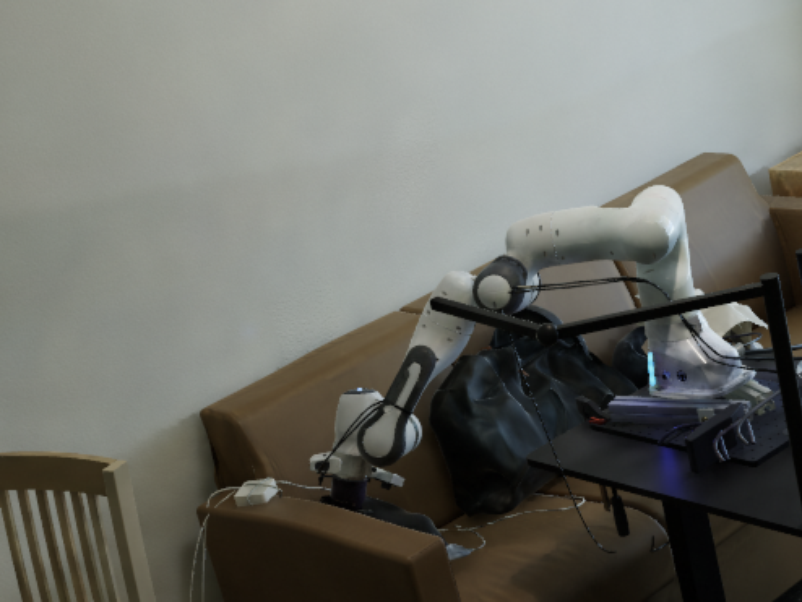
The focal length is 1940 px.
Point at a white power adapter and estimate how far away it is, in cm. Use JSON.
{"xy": [258, 487], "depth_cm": 412.8}
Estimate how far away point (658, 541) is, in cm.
420.0
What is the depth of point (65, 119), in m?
3.96
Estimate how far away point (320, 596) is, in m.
3.97
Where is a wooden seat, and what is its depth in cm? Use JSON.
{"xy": [44, 476], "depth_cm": 365.9}
